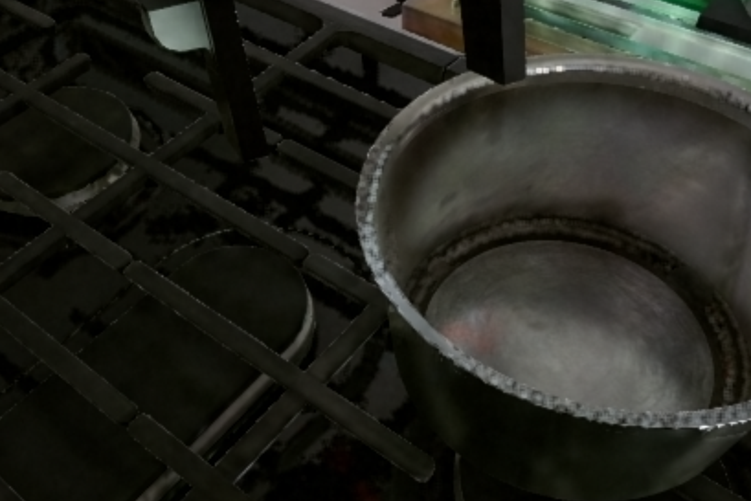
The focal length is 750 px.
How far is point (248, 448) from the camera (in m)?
0.27
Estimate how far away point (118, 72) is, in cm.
52.8
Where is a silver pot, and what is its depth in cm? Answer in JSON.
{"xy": [645, 331], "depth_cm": 29.0}
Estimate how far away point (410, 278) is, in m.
0.30
